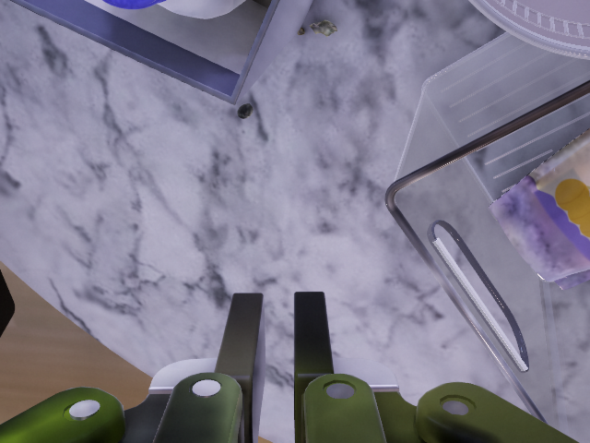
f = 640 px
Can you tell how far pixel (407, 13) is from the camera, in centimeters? 32.5 cm.
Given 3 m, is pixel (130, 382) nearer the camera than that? Yes.
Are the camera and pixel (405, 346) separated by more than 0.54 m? No.
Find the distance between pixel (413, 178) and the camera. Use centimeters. 22.8 cm.
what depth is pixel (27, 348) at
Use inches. 67.0 in.
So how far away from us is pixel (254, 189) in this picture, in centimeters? 39.9 cm.
